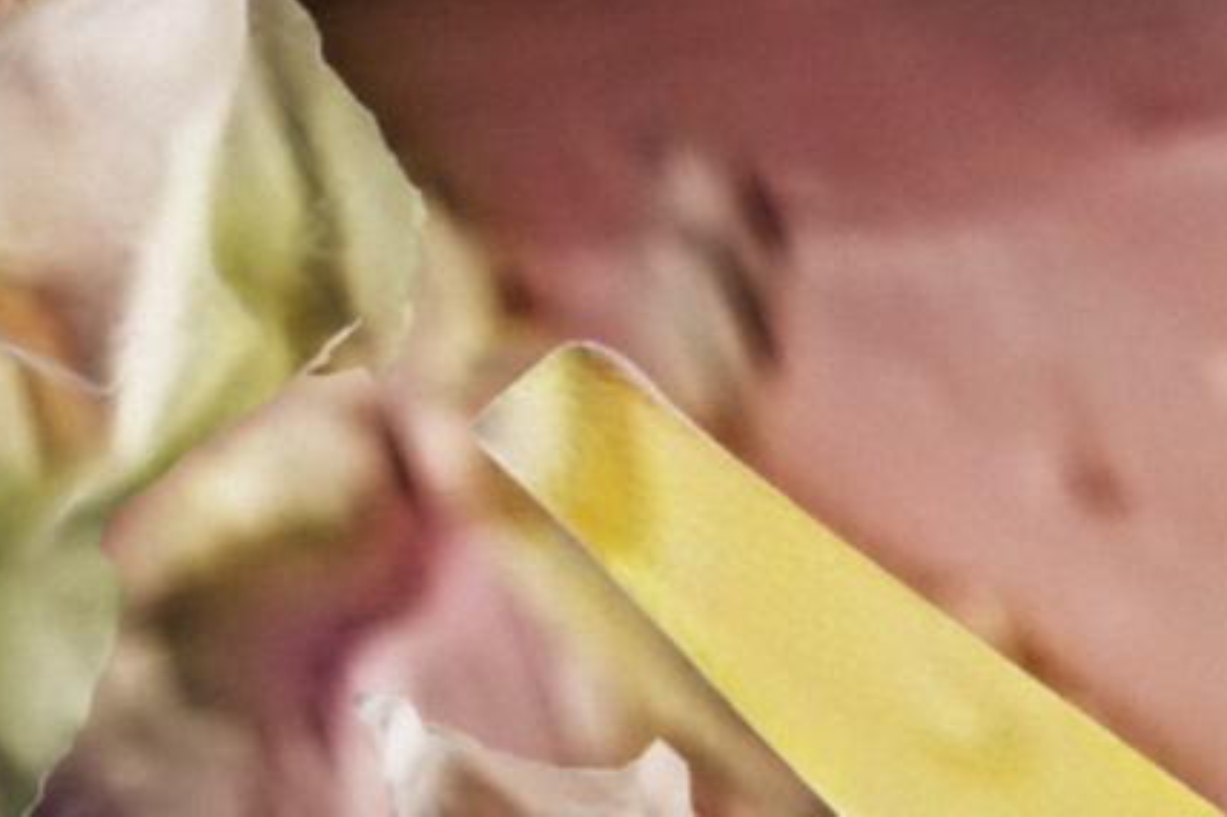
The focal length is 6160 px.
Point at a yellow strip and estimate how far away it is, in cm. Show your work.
Location: (872, 657)
Edge pixels: (760, 736), (885, 571)
Size in pixels = sqrt((885 - 760)^2 + (736 - 571)^2) = 207 px
Physical size ≈ 2.0 cm
Distance from the camera = focal length * physical size / size in pixels = 6160 * 2.0 / 207 = 59.5 cm
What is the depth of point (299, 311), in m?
0.621
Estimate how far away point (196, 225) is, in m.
0.617
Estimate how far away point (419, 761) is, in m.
0.595
